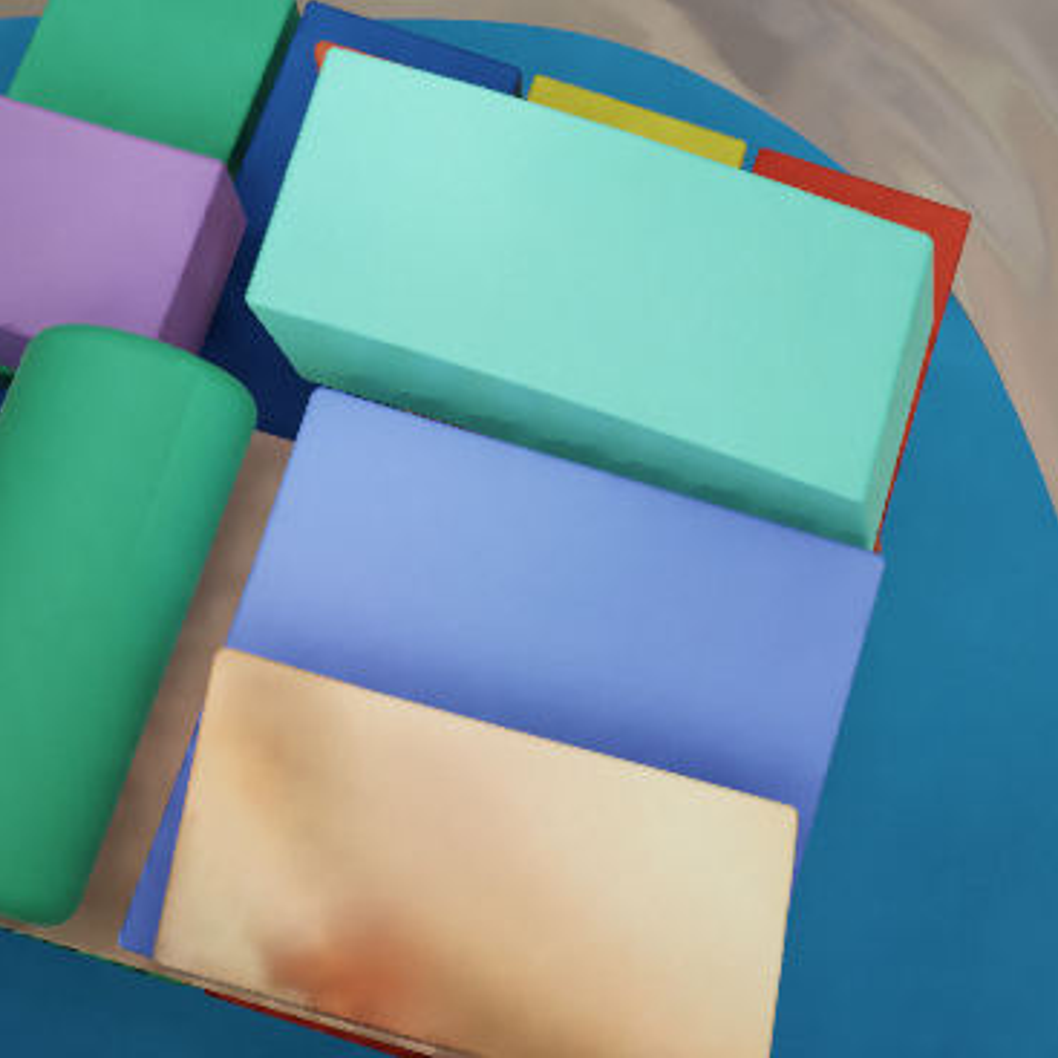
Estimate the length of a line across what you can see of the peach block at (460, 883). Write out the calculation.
Real size ≈ 7.3 cm
Opposite edges: (185, 806), (780, 974)
Size in pixels = √((780 − 185)² + (974 − 806)²) = 618 px
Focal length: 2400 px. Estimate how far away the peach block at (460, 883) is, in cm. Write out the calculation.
Depth = focal length × real size ÷ size in pixels = 2400 × 7.3 ÷ 618 = 28.3 cm
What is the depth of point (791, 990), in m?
0.43
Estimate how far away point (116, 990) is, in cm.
42.1
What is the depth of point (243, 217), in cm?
37.8
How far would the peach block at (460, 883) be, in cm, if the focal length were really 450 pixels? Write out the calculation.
Depth = focal length × real size ÷ size in pixels = 450 × 7.3 ÷ 618 = 5.3 cm
